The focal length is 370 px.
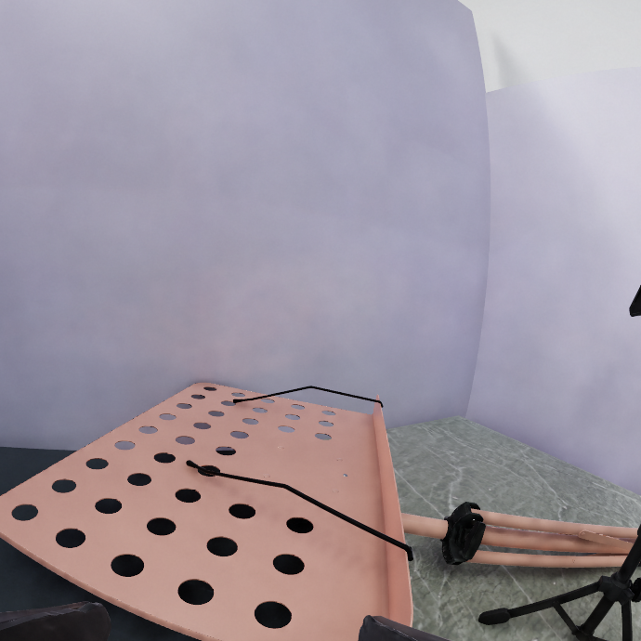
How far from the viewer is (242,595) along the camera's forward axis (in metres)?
0.149

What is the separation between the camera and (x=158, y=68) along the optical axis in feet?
1.393

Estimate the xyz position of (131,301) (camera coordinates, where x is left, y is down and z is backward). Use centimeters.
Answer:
(25.6, -3.1, -45.2)

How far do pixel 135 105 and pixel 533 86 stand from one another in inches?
35.86

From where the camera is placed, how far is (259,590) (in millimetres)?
156

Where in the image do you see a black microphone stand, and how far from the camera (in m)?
(487, 618), 0.223 m

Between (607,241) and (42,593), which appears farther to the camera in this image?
(607,241)

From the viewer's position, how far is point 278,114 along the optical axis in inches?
21.27

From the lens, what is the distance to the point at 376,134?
2.131 feet

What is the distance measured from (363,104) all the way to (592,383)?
0.722 metres

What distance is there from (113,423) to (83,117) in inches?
17.52

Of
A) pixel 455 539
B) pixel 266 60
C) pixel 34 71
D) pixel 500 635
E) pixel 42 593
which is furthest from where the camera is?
pixel 266 60

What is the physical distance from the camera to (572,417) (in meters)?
0.657

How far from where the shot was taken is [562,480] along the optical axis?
1.709 ft

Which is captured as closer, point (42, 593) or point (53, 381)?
point (42, 593)

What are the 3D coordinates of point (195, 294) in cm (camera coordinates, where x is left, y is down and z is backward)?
(17.8, -4.0, -50.3)

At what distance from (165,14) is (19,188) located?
364 millimetres

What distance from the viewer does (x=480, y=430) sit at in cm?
76.5
